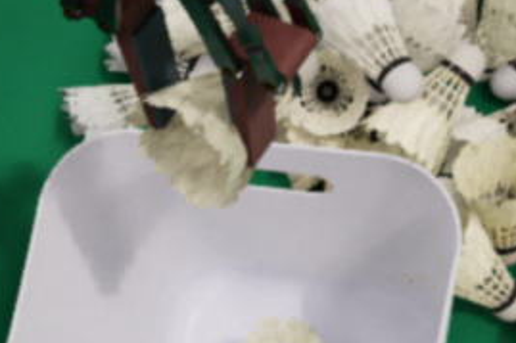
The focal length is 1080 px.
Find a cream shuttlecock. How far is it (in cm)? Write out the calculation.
Position in the image: (421, 135)
Edge pixels: (398, 149), (458, 44)
Span in the image = √((458 − 398)² + (149 − 44)²) = 121 px
True span ≈ 8.2 cm
Depth = focal length × true span ÷ span in the image = 1080 × 8.2 ÷ 121 = 73.2 cm
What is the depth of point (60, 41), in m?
0.894
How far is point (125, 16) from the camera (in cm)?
43.1
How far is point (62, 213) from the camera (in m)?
0.647
